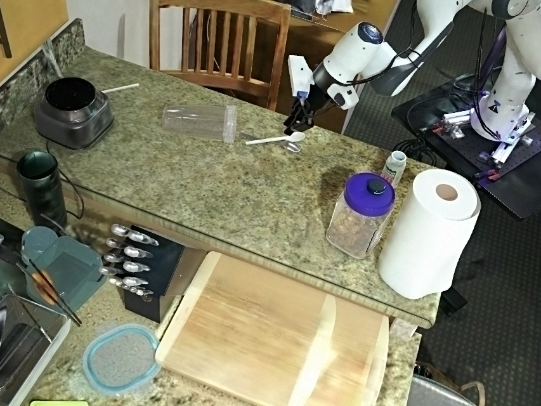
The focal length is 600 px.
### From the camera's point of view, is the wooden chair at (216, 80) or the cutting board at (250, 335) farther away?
the wooden chair

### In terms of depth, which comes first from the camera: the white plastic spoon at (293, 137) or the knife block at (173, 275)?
the knife block

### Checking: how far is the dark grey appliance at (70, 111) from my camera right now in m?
1.49 m

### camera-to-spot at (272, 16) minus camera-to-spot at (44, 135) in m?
0.45 m

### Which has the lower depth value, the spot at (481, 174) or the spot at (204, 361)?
the spot at (204, 361)

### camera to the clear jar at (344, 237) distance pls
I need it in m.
1.41 m

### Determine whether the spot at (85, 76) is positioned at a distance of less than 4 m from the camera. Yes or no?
yes

